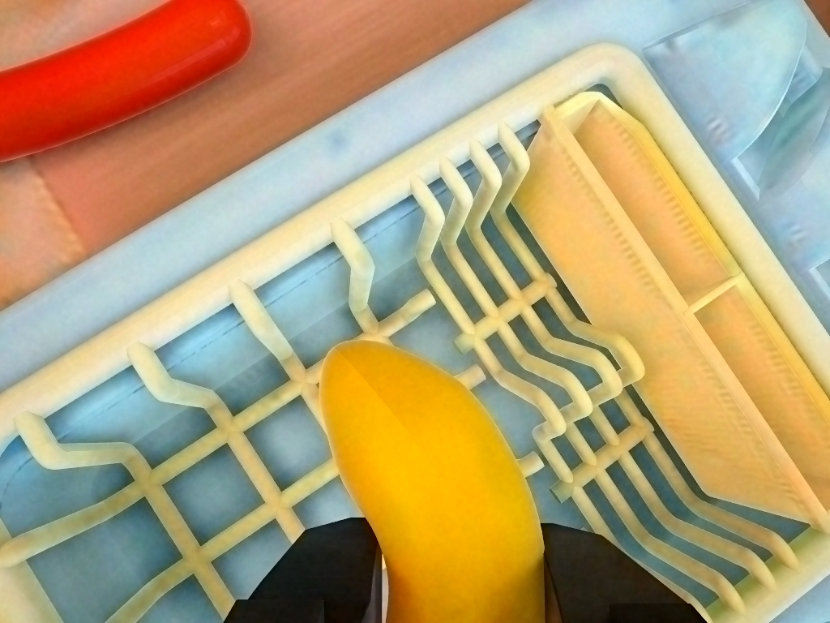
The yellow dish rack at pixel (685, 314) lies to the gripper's right.
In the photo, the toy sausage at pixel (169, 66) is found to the left of the gripper.
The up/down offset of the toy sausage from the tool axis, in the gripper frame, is 12.1 centimetres up.
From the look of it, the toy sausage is 22.8 centimetres from the camera.
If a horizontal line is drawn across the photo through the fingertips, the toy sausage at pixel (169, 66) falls above it.
